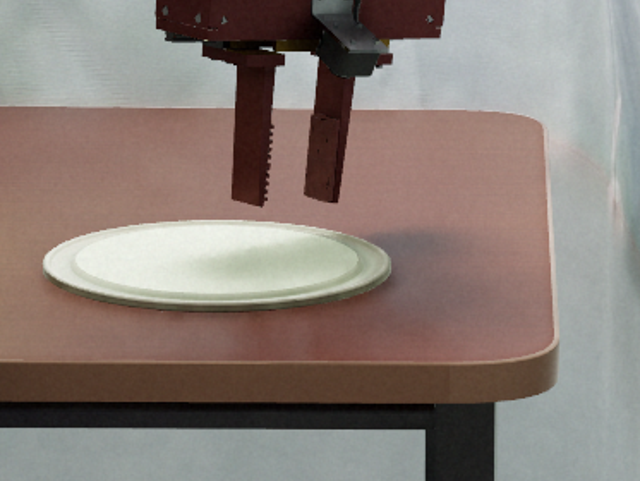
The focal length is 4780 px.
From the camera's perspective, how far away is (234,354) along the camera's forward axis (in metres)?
2.315

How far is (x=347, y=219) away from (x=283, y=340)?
0.261 meters

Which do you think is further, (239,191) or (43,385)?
(239,191)

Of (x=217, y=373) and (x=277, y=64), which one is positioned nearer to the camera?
(x=217, y=373)

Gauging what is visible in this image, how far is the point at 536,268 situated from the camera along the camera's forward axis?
2484 mm

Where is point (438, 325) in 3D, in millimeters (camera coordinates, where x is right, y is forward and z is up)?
(59, 2370, -42)

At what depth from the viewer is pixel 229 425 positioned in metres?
2.359

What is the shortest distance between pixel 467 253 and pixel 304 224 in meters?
0.108

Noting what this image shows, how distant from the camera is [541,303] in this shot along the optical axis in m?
2.414

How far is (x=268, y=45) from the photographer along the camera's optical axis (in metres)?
2.472

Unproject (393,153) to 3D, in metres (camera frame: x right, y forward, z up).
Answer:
(0.042, 2.751, 0.050)

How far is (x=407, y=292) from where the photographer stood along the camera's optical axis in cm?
243.4

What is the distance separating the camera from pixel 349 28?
2.461 meters

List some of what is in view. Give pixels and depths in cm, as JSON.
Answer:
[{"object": "white round disc", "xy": [314, 256], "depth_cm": 248.3}]

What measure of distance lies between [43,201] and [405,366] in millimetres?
392

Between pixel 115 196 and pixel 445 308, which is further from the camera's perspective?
pixel 115 196

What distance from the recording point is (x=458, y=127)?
2820 mm

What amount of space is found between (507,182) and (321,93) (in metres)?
0.200
